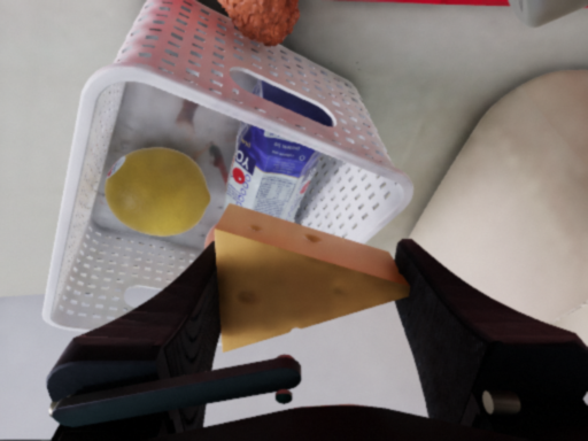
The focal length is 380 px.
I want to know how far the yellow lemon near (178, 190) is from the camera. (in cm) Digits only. 22.3
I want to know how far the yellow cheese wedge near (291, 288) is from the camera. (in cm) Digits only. 13.0
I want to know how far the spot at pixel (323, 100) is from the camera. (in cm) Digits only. 19.0
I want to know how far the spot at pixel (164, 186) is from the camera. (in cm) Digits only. 21.9
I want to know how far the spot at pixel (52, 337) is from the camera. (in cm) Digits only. 35.8
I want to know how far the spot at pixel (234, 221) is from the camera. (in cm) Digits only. 13.3
